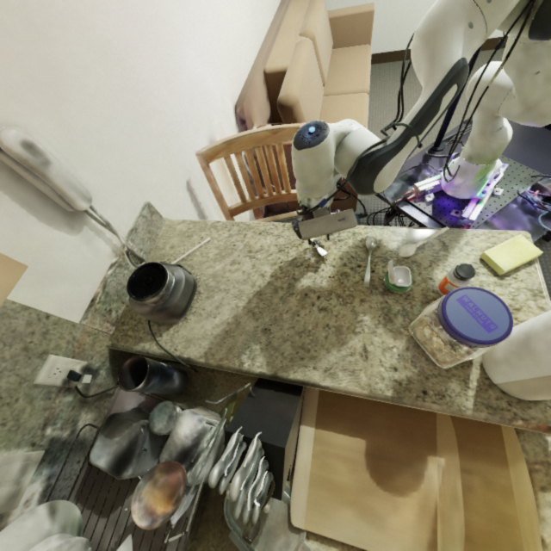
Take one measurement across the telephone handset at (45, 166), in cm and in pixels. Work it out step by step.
Physical span ≈ 5.8 cm
Edges: (38, 176), (54, 155)
Span in the image = √((54 − 38)² + (176 − 155)²) = 26 px
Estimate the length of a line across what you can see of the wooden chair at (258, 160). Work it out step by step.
Physical span ≈ 36.6 cm
Edges: (248, 130), (272, 203)
Span in the image = √((272 − 248)² + (203 − 130)²) = 77 px
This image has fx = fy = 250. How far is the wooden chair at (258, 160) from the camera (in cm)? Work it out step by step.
Distance = focal length × physical span / span in the image = 250 × 36.6 / 77 = 118.8 cm
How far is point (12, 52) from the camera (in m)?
0.54
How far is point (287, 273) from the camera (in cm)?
78.5
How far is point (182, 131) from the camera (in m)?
1.08
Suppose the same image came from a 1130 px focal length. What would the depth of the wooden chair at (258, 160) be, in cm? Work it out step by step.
Distance = focal length × physical span / span in the image = 1130 × 36.6 / 77 = 537.1 cm
